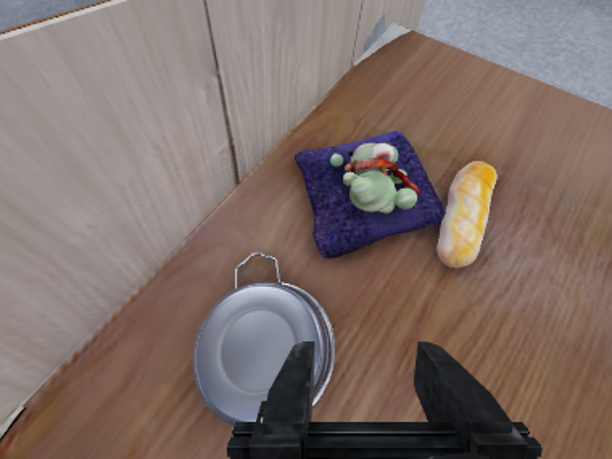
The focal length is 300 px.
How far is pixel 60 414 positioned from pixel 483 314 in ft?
1.037

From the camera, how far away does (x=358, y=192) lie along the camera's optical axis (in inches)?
8.40

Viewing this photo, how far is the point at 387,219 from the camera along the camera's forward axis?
0.795ft

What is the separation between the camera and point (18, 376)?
21.9 centimetres

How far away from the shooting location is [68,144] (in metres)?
0.158

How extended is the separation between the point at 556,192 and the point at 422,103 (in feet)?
0.491

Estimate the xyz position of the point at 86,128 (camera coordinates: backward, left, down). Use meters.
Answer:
(-0.160, 0.112, -0.053)

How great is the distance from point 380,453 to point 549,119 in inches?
13.31

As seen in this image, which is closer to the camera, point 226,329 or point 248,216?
point 226,329

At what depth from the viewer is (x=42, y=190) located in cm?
16.2

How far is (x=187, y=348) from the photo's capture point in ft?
0.778

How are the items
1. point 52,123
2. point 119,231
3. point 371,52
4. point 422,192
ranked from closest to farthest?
point 52,123, point 119,231, point 422,192, point 371,52

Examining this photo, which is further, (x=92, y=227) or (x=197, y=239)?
(x=197, y=239)

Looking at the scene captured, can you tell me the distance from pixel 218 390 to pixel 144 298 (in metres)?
0.108

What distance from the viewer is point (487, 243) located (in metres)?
0.240

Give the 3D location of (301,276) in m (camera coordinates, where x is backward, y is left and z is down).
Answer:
(-0.248, 0.002, 0.038)

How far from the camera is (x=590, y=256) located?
0.745ft
